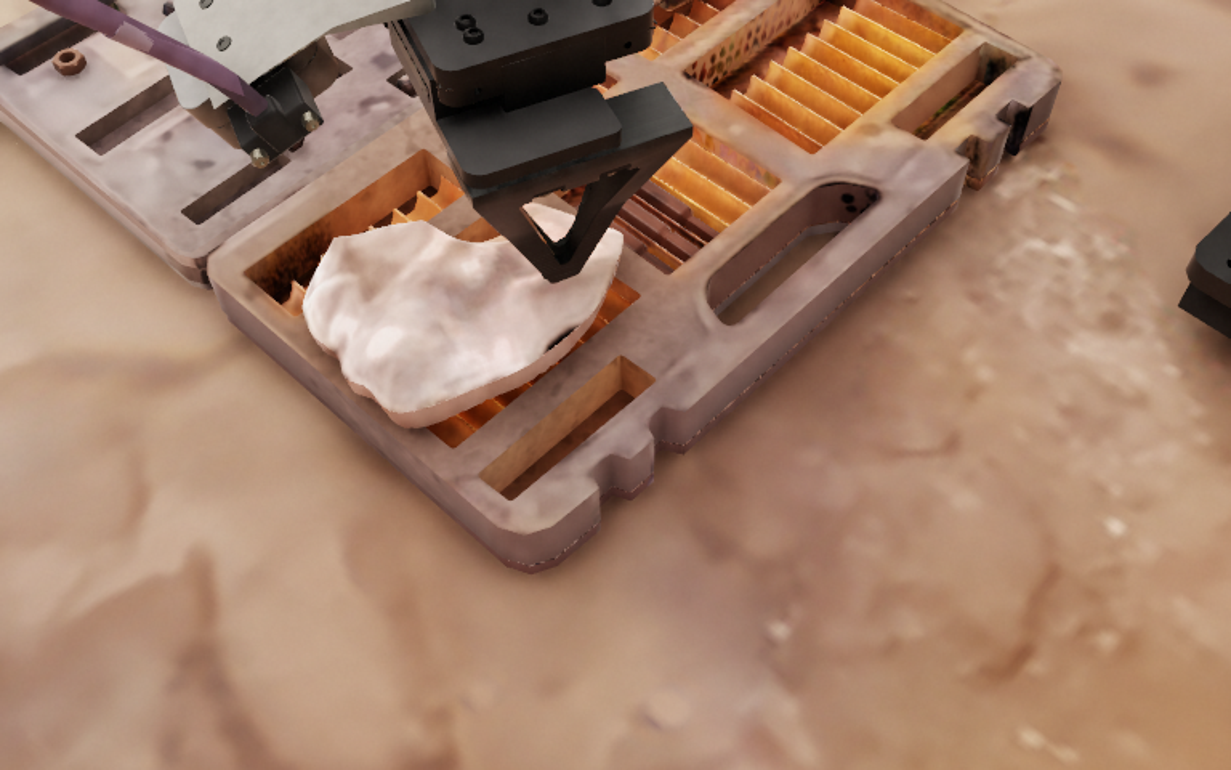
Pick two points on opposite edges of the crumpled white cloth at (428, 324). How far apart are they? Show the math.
Physical span ≈ 10.6 cm
Edge pixels: (304, 319), (586, 331)
Apparent span = √((586 − 304)² + (331 − 319)²) = 282 px
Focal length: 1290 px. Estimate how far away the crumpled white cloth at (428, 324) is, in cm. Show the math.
Depth = focal length × physical span / apparent span = 1290 × 10.6 / 282 = 48.5 cm
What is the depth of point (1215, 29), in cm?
63.1
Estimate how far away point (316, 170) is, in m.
0.55
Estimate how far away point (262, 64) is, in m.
0.35
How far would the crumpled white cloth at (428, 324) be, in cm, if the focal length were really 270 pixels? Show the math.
Depth = focal length × physical span / apparent span = 270 × 10.6 / 282 = 10.1 cm
